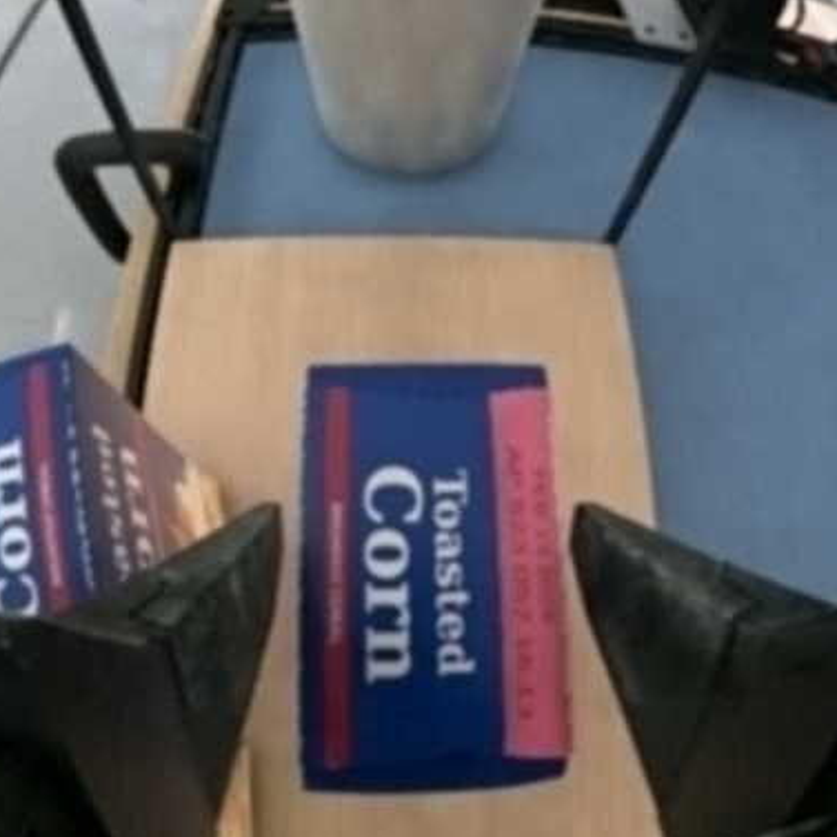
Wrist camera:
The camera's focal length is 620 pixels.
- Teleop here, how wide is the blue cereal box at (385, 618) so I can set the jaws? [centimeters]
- 4.4 cm.
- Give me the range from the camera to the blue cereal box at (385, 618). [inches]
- 3.7 in.
